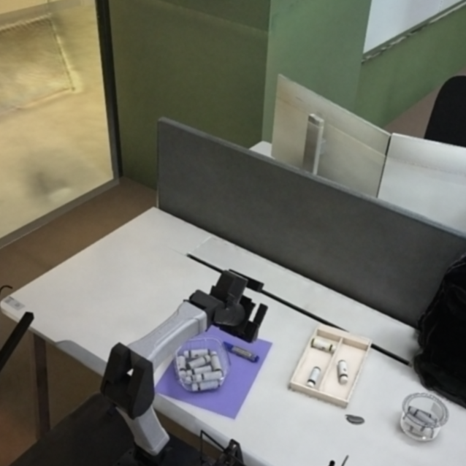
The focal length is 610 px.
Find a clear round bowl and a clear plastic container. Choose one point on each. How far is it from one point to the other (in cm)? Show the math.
Clear round bowl: pixel (408, 426), depth ≈ 170.9 cm
Clear plastic container: pixel (199, 362), depth ≈ 179.4 cm
Offset in the image plane ≈ 61.5 cm
Depth offset = 179.4 − 170.9 = 8.5 cm
Total distance = √(offset in the image plane² + depth offset²) = √(61.5² + 8.5²) = 62.1 cm
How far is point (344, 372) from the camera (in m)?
1.862
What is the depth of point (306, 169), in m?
2.461
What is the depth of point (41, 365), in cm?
226.1
